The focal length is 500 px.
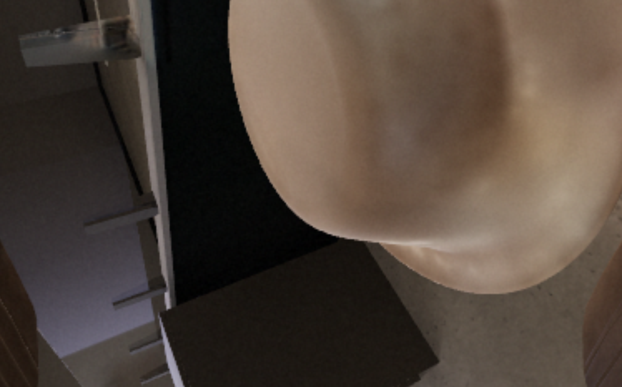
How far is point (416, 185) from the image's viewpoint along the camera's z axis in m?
0.12

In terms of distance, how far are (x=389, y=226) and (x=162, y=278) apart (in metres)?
1.93

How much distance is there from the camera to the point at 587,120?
0.11 metres

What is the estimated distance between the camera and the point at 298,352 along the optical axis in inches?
73.11

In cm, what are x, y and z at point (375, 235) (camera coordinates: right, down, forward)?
(1.7, 1.1, 13.9)

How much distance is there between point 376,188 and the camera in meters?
0.12

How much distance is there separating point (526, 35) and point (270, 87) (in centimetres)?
7.2

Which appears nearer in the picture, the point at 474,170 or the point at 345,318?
the point at 474,170

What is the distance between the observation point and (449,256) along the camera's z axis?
16.8 centimetres

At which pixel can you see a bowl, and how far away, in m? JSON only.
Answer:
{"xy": [376, 77], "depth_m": 0.105}

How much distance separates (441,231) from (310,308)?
187.4 cm

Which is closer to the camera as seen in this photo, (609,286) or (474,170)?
(609,286)

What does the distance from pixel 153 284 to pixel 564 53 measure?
6.438 feet

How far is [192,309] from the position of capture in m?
1.88

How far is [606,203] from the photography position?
0.11 meters

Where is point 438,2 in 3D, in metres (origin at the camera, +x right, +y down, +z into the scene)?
(0.026, -0.040, 0.103)

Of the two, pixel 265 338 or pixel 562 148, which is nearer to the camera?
pixel 562 148

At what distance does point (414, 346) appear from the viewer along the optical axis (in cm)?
194.9
